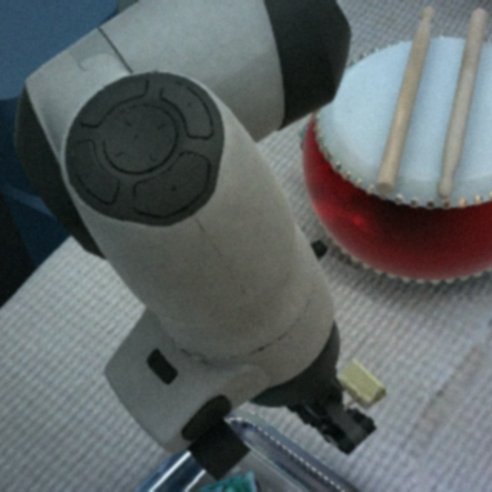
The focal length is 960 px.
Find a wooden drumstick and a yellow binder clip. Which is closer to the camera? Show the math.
Wooden drumstick: pixel (415, 62), depth ~ 84.7 cm
Yellow binder clip: pixel (354, 377), depth ~ 69.2 cm
Depths: 69.2 < 84.7
Answer: yellow binder clip
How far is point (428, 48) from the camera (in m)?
0.869
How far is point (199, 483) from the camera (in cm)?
76.9
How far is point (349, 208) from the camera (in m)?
0.817
